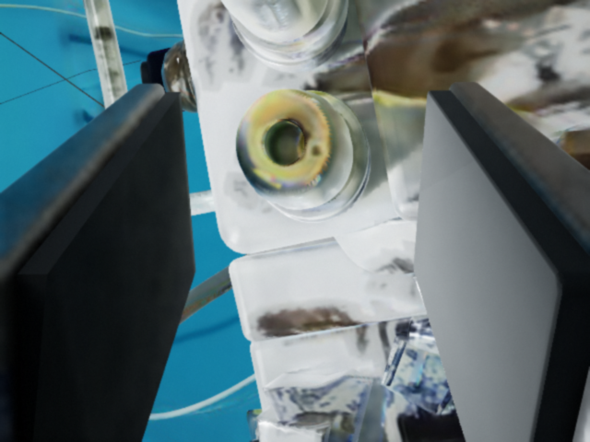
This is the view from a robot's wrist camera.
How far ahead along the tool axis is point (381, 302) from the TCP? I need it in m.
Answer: 0.026 meters in the pointing direction.
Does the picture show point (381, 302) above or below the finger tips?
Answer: In the picture, point (381, 302) is below the finger tips.
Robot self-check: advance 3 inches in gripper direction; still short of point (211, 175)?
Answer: Nope
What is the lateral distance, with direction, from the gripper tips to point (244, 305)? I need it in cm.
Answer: Estimate: 1.3 centimeters to the left.
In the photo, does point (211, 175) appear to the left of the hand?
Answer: Yep
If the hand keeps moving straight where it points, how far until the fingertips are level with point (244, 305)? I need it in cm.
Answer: Around 2.8 centimeters to go.
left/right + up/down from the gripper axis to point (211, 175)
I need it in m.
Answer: Go 0.019 meters to the left and 0.011 meters down.
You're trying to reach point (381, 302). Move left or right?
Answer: Looks like right.
